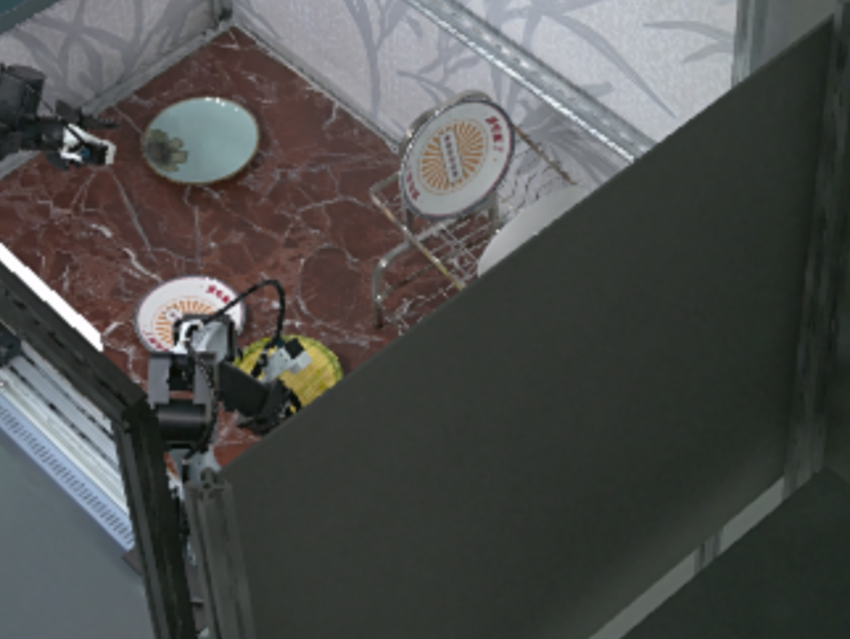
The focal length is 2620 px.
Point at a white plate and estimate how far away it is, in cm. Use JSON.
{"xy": [439, 157], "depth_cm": 388.2}
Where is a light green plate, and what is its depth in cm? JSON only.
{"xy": [209, 135], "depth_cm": 444.5}
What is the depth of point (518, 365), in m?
3.203
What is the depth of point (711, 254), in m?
3.392
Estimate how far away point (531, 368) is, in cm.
323.0
